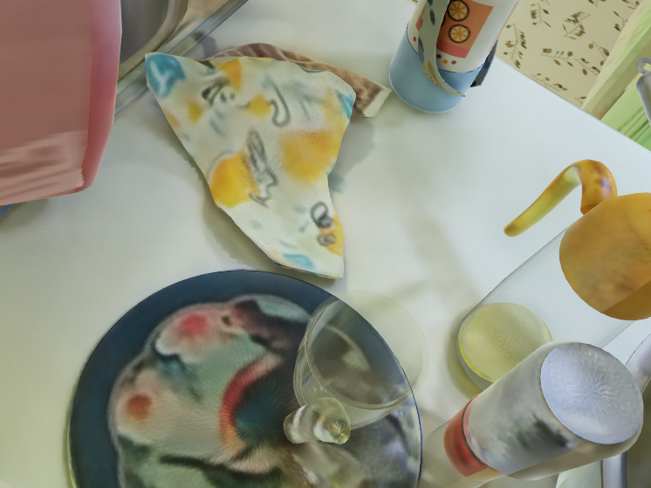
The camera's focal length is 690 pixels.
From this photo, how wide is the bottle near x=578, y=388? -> 2.3 inches
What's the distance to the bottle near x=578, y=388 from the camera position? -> 12.6 inches
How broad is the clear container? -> 2.8 inches
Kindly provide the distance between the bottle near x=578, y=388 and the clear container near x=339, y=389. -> 6.2 inches
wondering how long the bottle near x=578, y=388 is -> 3.6 inches
